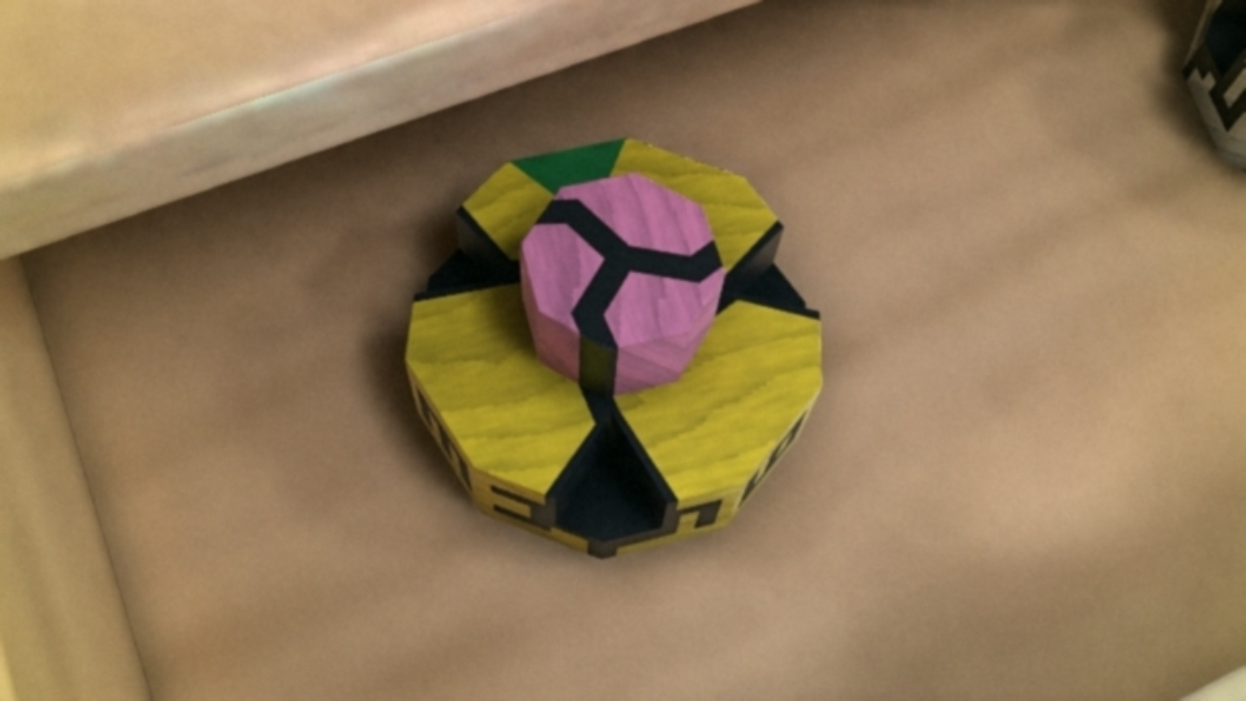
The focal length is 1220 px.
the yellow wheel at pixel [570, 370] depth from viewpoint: 170 mm
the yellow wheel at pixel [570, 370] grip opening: 63 mm
